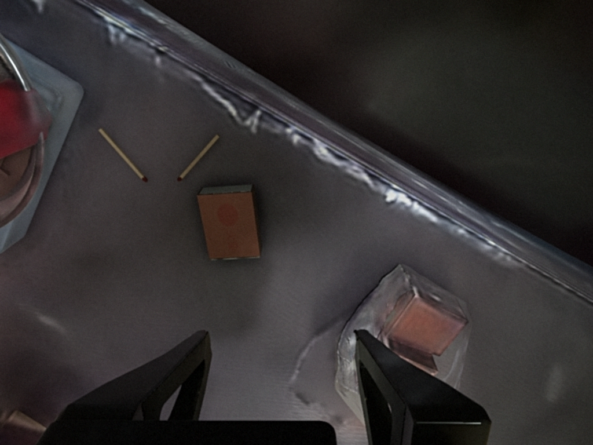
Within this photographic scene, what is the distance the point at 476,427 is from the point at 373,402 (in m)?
0.061

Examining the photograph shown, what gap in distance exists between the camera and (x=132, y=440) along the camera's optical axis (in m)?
0.090

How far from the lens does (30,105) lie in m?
0.198

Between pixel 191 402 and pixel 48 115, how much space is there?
6.24 inches

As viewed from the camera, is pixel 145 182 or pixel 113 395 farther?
pixel 145 182

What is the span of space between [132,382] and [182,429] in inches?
1.22

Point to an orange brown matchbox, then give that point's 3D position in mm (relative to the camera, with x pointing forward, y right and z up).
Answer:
(235, 214), at (265, -40, 5)

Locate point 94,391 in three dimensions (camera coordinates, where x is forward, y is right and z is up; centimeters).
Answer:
(10.9, -5.4, -4.5)

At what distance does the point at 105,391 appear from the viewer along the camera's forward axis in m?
0.110

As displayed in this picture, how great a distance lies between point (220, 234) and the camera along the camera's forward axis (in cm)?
27.2

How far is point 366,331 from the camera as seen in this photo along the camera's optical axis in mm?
167

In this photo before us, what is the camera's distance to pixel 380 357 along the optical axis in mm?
136

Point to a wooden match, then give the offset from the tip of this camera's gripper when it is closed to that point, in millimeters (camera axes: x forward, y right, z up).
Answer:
(116, 146), offset (85, -108, 99)

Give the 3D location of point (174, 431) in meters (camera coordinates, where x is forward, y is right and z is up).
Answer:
(0.092, -0.027, -0.047)

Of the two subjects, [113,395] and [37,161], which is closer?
[113,395]

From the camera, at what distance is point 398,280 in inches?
11.16

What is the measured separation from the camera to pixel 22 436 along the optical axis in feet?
1.186

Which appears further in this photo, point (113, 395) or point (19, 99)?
point (19, 99)
